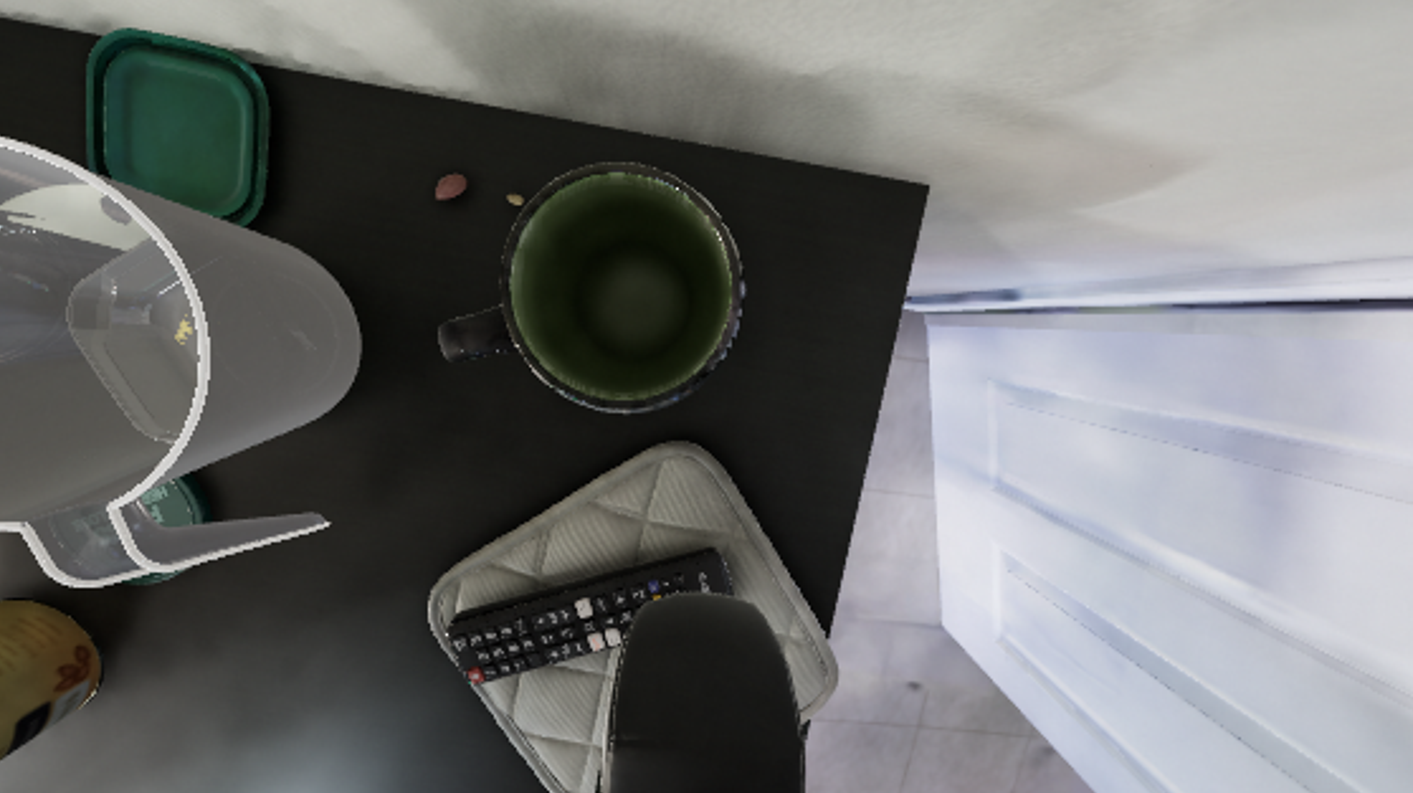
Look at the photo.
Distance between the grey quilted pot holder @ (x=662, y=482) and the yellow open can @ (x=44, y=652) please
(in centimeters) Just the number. 37
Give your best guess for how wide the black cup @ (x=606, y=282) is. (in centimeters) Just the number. 9
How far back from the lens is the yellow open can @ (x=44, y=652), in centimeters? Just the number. 28
